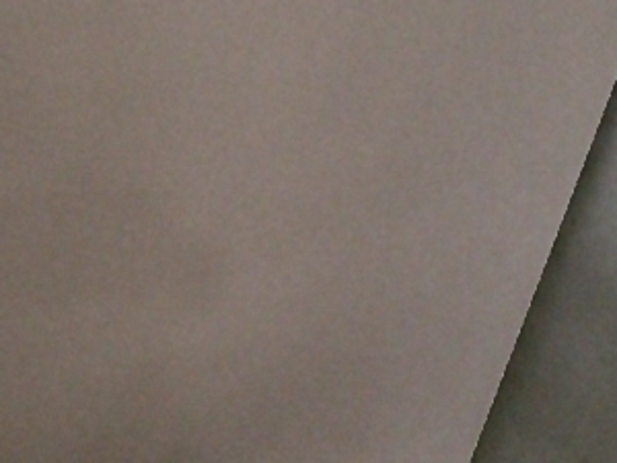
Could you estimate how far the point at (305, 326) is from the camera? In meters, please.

0.120

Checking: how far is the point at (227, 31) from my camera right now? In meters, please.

0.083

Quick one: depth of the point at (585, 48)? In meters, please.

0.121

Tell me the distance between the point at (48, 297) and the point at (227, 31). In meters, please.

0.027

